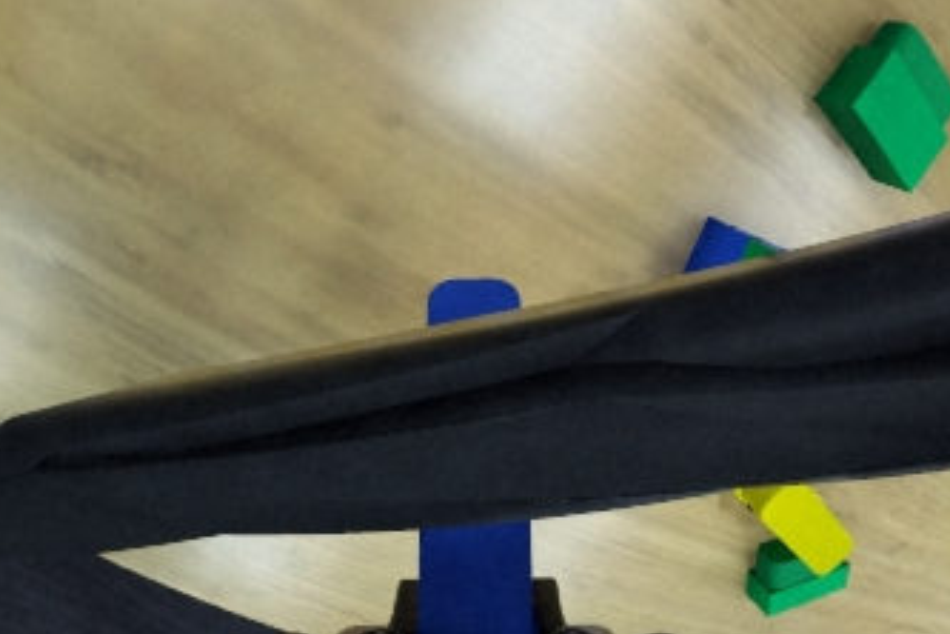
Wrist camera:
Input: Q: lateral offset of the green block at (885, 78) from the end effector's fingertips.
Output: Right 19.0 cm
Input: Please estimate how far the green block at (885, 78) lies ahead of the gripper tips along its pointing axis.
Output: 7.6 cm
